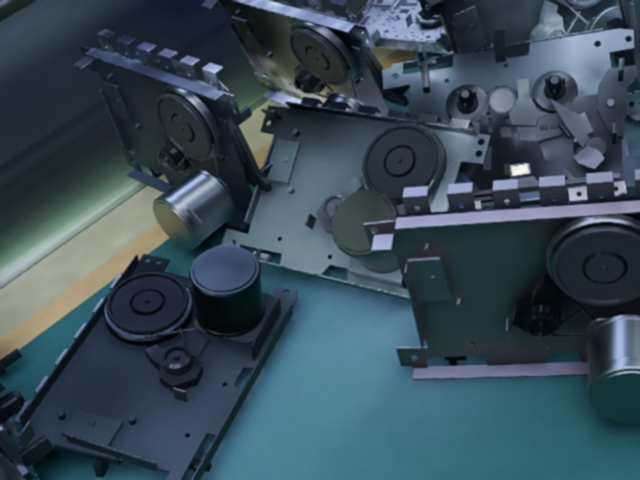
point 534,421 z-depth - 43.6 centimeters
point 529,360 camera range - 45.6 centimeters
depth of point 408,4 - 69.2 centimeters
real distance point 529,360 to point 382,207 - 9.0 centimeters
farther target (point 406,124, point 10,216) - point 10,216
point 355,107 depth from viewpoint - 58.0 centimeters
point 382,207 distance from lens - 48.0 centimeters
